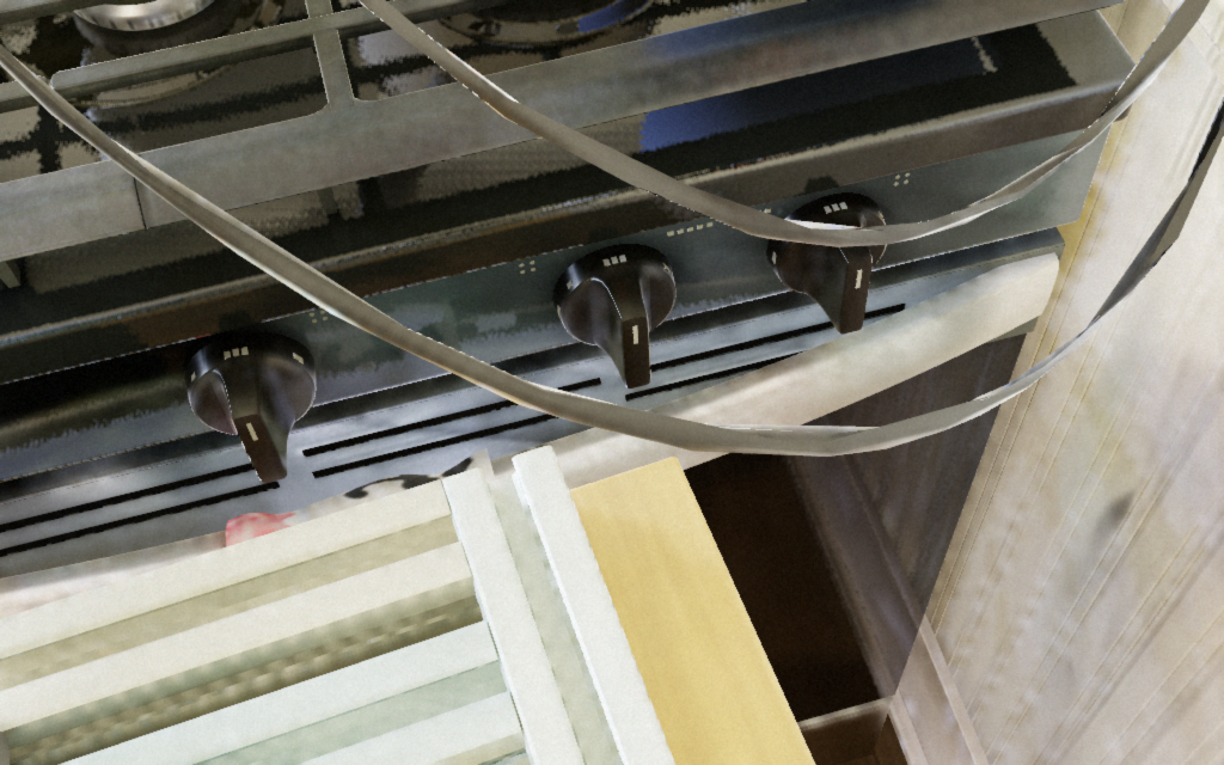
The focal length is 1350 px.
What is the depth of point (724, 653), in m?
0.436
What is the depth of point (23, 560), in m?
0.625
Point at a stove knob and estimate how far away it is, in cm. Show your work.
Pixel: (603, 294)
Edges: (590, 344), (669, 261)
Apparent size = sqrt((669 - 590)**2 + (344 - 261)**2) = 115 px
Physical size ~ 5.0 cm
Distance from the camera = focal length * physical size / apparent size = 1350 * 5.0 / 115 = 58.7 cm
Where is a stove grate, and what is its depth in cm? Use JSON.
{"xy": [432, 127], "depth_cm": 48.9}
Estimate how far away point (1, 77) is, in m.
0.600
